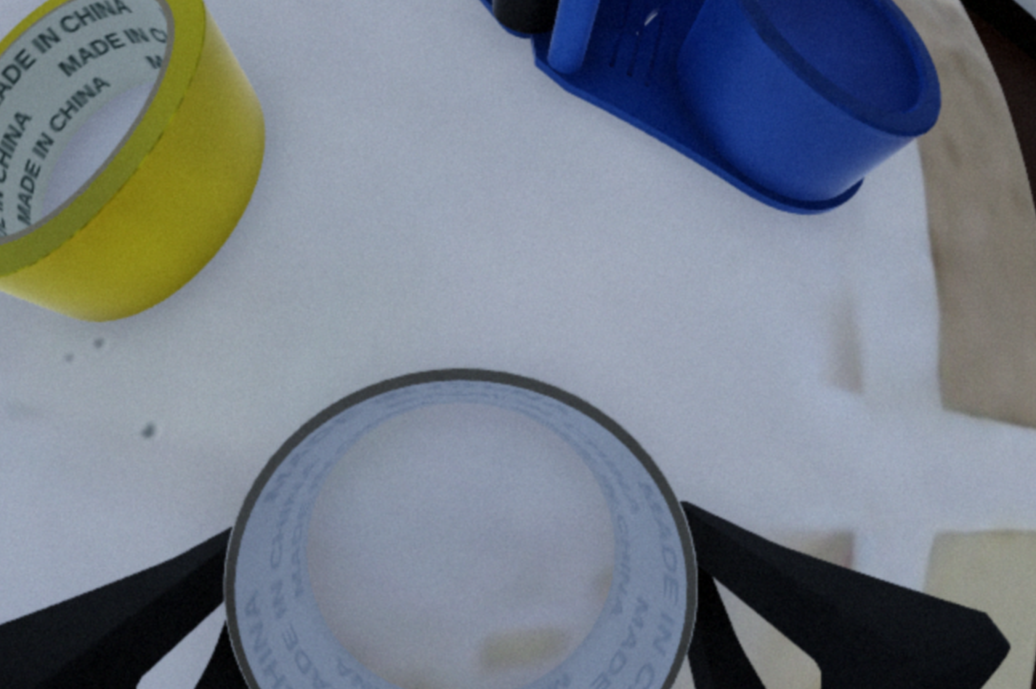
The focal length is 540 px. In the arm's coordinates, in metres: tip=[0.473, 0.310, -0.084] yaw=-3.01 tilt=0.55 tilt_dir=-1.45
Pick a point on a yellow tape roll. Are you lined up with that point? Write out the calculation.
Yellow tape roll: pixel (132, 245)
Where the gripper would land: (473, 527)
Gap right in the image ≈ -0.076 m
Gap up in the image ≈ 0.065 m
Image right, in the arm's axes = (cos(yaw), sin(yaw)) = (cos(-3.01), sin(-3.01)) = (-0.991, -0.131)
Image up, in the arm's axes = (-sin(yaw), cos(yaw)) = (0.131, -0.991)
Move = gap right × image right + gap up × image up = -0.076 × (-0.991, -0.131) + 0.065 × (0.131, -0.991) = (0.084, -0.054) m
Goal = tip + move = (0.473, 0.310) + (0.084, -0.054) = (0.557, 0.256) m
Length of the move = √(0.084² + (-0.054)²) = 0.100 m
Lined up (within 0.02 m)? 0.100 ≥ 0.02, so no
